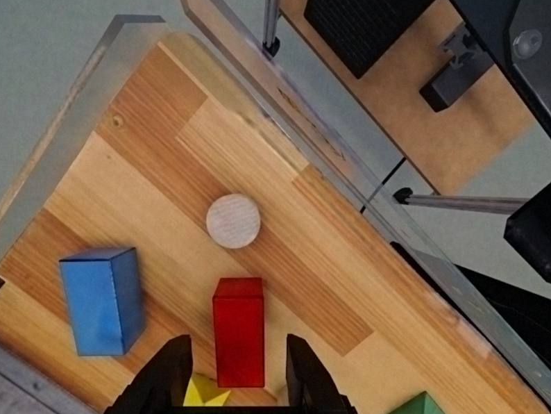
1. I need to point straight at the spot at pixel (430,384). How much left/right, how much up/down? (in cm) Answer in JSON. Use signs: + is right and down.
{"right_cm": 14.2, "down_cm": 5.4}
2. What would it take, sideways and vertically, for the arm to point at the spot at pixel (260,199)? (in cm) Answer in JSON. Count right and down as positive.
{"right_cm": 1.4, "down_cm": -8.3}
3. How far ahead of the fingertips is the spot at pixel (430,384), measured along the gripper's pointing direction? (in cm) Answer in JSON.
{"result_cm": 3.1}
